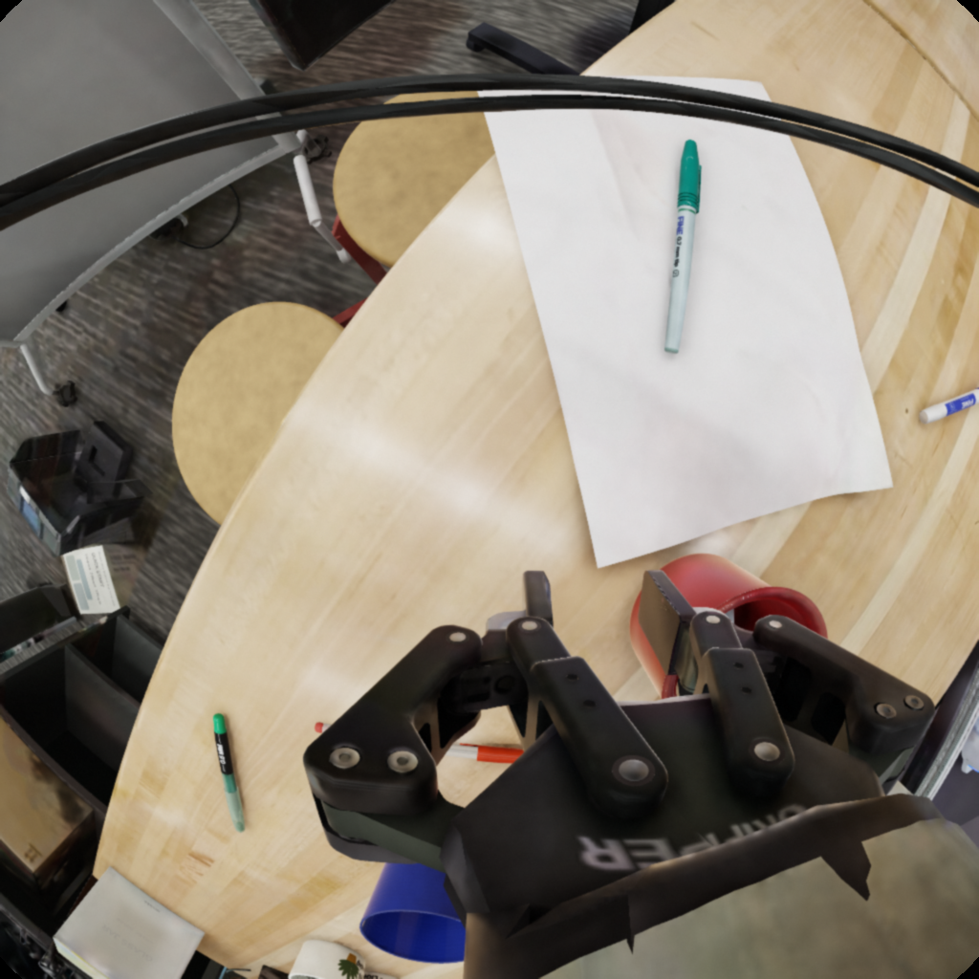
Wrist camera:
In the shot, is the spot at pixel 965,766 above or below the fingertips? Below.
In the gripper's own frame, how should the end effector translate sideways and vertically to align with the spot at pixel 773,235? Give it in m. Right 0.136 metres, up 0.175 metres.
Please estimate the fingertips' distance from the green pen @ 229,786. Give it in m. 0.327 metres.
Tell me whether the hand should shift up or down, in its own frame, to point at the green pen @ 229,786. Down.
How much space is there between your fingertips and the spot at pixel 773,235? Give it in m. 0.245 metres.
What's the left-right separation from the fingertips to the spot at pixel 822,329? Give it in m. Right 0.168 metres.
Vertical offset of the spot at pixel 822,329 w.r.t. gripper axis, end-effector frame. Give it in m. Up 0.119 metres.
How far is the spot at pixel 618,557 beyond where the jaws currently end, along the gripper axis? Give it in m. 0.072 metres.
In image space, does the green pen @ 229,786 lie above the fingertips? No.
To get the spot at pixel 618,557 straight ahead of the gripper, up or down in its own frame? Down.
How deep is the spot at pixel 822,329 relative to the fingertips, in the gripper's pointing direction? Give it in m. 0.097 metres.
